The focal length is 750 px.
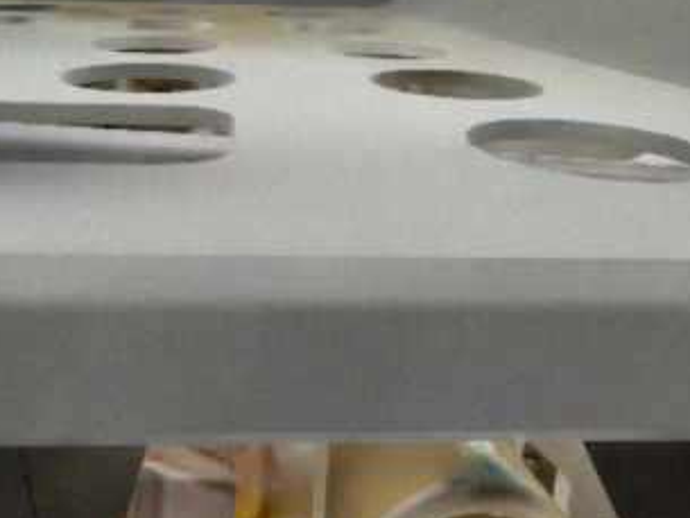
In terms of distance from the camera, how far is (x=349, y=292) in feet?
0.087

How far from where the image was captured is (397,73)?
72mm

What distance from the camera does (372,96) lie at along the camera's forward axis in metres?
0.059

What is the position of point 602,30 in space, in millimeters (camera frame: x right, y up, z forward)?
(29, 26, 89)

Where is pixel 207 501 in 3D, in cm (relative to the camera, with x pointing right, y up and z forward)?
(-2.3, -4.0, 12.0)

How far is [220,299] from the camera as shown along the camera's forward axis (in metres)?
0.026

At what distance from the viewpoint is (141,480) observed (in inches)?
4.62

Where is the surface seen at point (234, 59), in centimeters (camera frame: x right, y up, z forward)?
(-1.1, 1.9, 7.3)

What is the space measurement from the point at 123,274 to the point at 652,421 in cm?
2.1

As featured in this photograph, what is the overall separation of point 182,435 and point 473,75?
0.180ft

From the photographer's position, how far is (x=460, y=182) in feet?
0.125

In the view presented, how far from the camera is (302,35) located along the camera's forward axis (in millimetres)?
96

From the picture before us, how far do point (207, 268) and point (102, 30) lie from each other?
2.97 inches

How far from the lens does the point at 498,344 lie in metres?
0.028

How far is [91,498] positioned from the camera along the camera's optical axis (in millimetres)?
78
